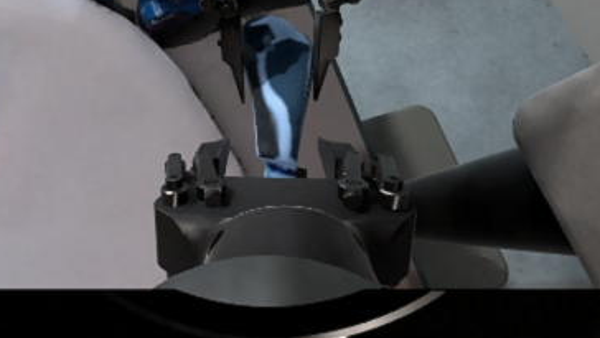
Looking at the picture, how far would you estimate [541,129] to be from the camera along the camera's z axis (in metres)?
0.344

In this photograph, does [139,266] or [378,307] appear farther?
[139,266]

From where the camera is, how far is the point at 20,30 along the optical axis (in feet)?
1.097

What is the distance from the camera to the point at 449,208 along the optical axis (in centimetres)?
58.4

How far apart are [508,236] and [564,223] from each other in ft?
0.418

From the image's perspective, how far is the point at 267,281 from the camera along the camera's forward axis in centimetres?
5.1

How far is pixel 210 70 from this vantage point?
0.381 m

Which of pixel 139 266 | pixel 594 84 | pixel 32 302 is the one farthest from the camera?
pixel 139 266

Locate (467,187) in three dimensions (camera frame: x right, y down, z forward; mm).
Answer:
(216, 18, 533)

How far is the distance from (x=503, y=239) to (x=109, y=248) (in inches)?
18.24

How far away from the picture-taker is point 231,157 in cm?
35.4

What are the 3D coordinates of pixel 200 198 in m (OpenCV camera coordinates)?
(-0.038, 0.010, 0.127)

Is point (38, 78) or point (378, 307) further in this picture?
point (38, 78)

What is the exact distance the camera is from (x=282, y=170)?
9.24 inches

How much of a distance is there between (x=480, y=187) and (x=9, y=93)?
22.45 inches

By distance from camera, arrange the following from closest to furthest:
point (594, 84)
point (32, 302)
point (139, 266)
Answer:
point (32, 302), point (594, 84), point (139, 266)

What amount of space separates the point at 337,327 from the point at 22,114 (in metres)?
0.433

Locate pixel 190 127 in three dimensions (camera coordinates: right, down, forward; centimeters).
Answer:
(-11.6, -4.3, 34.6)

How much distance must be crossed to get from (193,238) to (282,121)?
12.6 centimetres

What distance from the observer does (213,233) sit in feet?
0.355

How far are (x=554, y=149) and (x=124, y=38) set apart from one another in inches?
16.58

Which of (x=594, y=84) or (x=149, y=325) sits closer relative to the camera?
(x=149, y=325)

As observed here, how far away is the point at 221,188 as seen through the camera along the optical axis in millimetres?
128
